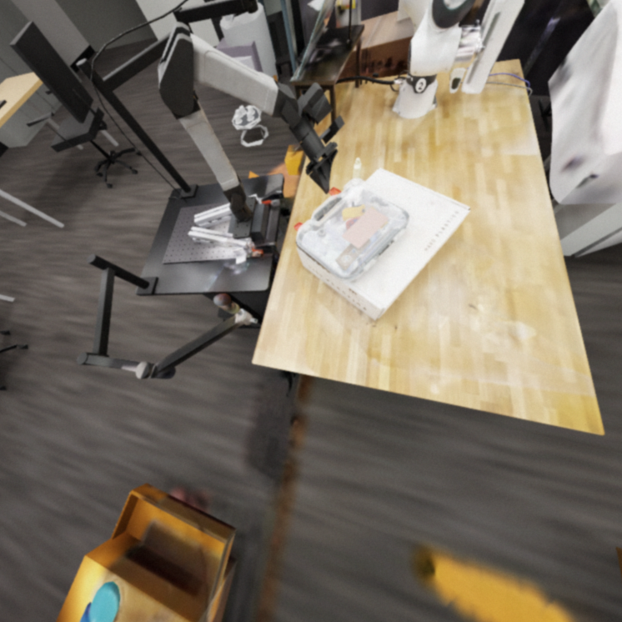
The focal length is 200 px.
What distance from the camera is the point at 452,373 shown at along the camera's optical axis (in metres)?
0.563

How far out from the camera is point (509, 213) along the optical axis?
0.686 meters

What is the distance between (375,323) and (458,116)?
1009mm

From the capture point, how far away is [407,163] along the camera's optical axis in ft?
2.735

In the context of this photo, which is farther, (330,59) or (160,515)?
(160,515)

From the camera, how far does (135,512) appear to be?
1088 mm

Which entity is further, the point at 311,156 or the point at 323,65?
the point at 323,65

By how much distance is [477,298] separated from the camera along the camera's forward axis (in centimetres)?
61.6

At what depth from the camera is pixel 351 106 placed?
1017mm

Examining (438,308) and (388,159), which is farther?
(388,159)

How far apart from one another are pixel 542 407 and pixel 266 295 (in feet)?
4.125

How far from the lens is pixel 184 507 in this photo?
1052mm

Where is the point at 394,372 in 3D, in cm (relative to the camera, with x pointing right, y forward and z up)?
(24.2, 58.8, -18.0)

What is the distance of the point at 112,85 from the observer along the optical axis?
0.643m

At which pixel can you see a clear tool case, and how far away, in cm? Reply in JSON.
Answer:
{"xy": [363, 233], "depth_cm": 53.5}

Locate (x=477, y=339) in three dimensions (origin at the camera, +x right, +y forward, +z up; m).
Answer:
(0.474, 0.580, -0.084)

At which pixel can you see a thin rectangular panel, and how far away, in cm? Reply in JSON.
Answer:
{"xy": [300, 59], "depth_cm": 86.1}

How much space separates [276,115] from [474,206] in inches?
28.07

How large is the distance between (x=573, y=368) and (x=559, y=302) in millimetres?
182
